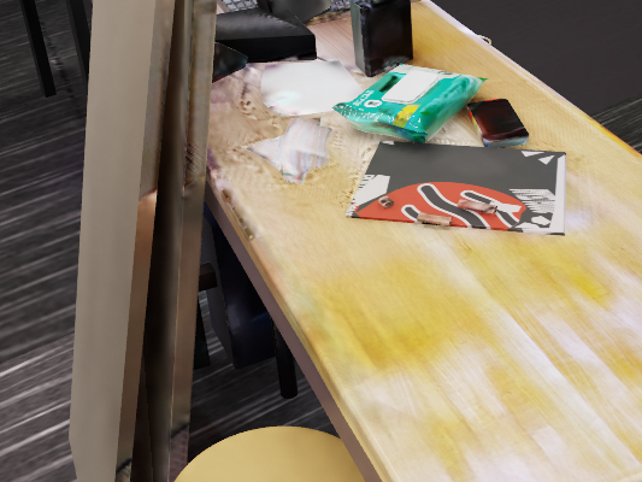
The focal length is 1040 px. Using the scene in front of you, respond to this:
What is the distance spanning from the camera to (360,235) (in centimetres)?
144.4

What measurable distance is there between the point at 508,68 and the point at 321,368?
81.9 centimetres

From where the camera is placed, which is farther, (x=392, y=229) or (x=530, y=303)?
(x=392, y=229)

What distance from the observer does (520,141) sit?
160.9 centimetres

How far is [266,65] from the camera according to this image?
1.927 meters

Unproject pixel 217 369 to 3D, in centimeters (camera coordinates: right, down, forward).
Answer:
(-26.7, 33.1, 267.5)

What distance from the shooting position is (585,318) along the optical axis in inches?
49.59

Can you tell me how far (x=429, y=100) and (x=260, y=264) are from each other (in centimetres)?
42.0

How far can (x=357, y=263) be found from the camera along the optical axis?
139.0 centimetres

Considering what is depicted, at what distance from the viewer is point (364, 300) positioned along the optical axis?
1.322 m

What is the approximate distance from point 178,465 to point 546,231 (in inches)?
34.96

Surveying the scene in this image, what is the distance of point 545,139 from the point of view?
5.329 ft

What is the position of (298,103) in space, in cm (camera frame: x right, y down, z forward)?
(-3.9, -23.8, 179.0)

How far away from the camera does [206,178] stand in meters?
1.670

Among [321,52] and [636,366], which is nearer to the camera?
[636,366]

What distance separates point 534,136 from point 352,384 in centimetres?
62.5

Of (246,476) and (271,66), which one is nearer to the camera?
(246,476)
